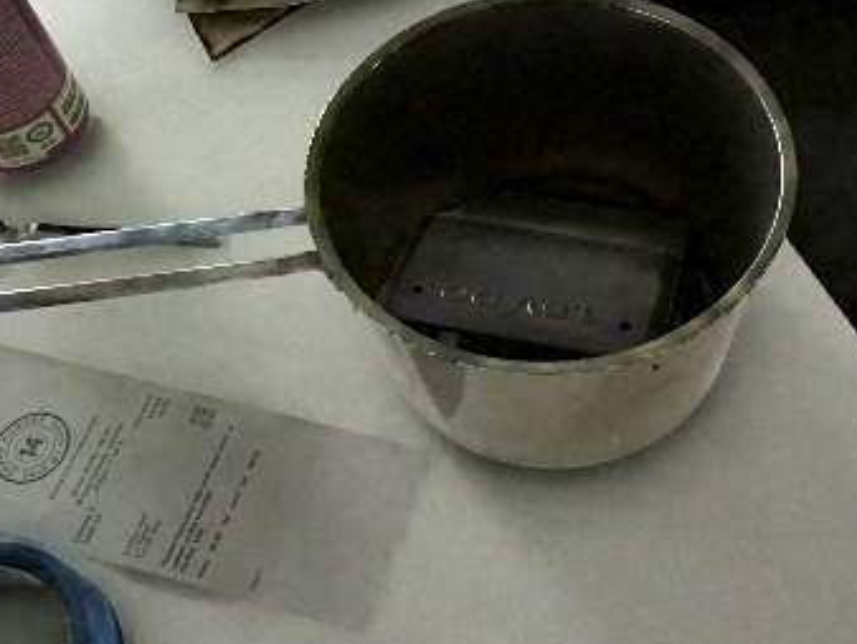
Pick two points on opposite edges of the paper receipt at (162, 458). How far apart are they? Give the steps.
Physical size ≈ 7.9 cm
Endpoints: (132, 567), (182, 391)
Apparent size = sqrt((182 - 132)^2 + (567 - 391)^2) = 183 px
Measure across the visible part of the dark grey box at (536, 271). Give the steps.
Physical size ≈ 10.1 cm
Endpoints: (403, 249), (674, 294)
Apparent size = sqrt((674 - 403)^2 + (294 - 249)^2) = 275 px
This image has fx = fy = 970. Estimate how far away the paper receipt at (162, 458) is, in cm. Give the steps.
Depth = focal length * physical size / apparent size = 970 * 7.9 / 183 = 41.9 cm
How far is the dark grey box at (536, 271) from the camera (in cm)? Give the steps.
Depth = focal length * physical size / apparent size = 970 * 10.1 / 275 = 35.6 cm
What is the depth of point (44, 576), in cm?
36.1
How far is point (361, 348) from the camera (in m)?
0.432
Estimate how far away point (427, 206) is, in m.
0.443
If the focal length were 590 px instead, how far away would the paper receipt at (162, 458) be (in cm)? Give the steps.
Depth = focal length * physical size / apparent size = 590 * 7.9 / 183 = 25.5 cm
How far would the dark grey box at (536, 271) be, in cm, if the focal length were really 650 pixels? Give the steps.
Depth = focal length * physical size / apparent size = 650 * 10.1 / 275 = 23.9 cm
